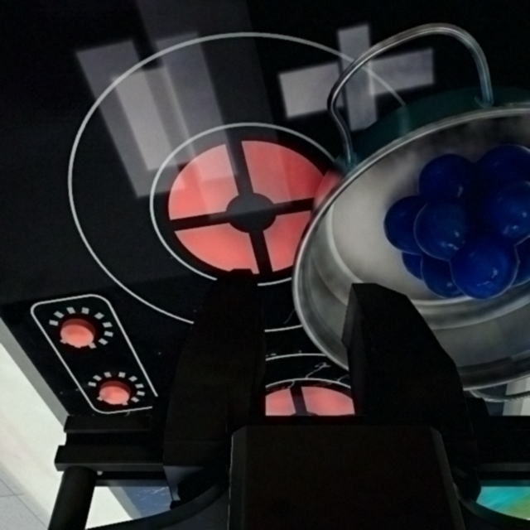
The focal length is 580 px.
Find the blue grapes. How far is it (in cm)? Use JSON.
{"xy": [465, 250], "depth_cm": 14.9}
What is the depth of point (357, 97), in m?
0.154
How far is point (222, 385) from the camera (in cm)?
11.4
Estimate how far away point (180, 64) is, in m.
0.148
